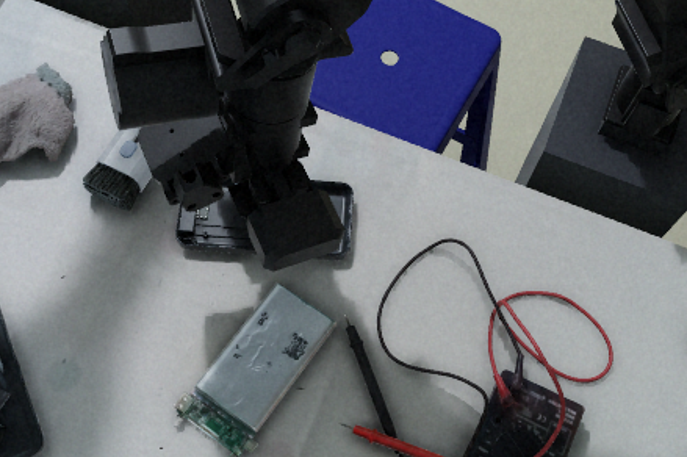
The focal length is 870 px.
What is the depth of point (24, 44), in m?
0.795
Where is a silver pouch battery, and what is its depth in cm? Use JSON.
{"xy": [279, 346], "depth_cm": 68.8}
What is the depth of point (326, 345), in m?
0.703
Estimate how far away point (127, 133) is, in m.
0.733
